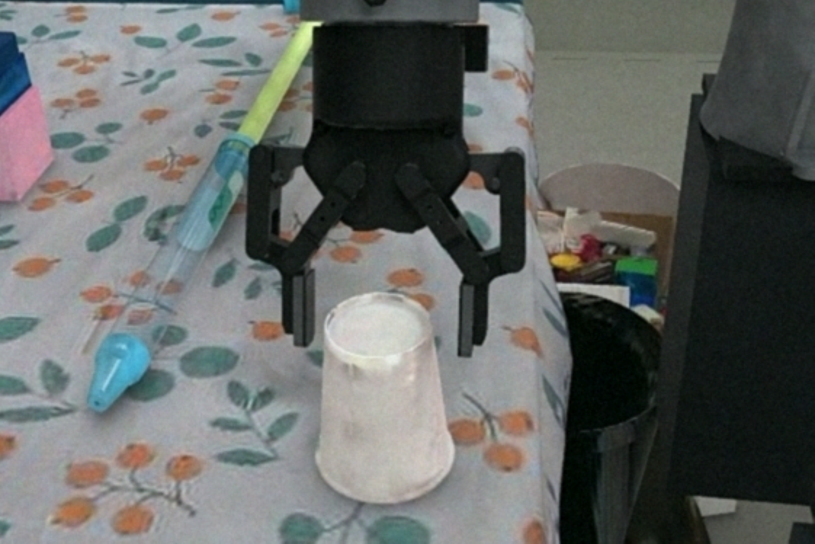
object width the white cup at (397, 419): 6.2 cm.
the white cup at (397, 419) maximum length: 10.8 cm.
